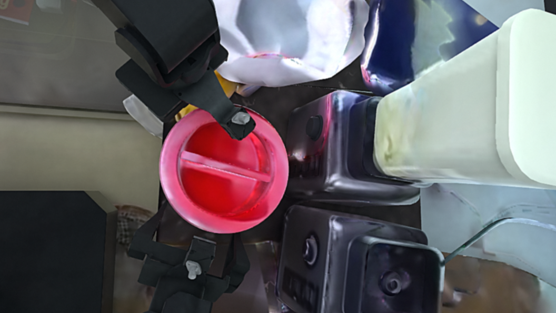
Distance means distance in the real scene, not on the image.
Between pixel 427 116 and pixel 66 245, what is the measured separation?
94.8 cm

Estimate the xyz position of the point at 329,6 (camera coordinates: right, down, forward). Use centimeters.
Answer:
(8.0, -23.6, 55.0)

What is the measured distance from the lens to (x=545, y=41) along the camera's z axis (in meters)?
0.290

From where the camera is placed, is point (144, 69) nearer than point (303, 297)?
Yes

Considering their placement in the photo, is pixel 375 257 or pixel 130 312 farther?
pixel 130 312

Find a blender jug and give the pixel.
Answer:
(514,110)

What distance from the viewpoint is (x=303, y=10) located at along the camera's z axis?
0.546m

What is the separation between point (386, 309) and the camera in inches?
20.53

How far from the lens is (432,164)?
37.8cm

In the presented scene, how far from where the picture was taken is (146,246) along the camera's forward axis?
41.4 cm

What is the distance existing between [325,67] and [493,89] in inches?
12.06

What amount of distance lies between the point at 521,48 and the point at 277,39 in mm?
342

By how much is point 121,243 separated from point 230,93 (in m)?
0.780

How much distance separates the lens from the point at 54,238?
928 mm

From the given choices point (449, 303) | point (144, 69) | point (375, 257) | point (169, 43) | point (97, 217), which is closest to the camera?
point (169, 43)

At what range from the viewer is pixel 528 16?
289mm

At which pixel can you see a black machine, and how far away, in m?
(368, 280), 0.518 m

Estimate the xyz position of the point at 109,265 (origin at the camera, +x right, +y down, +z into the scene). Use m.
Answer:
(-0.499, 0.321, 1.053)

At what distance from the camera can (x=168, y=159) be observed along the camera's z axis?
1.413 ft
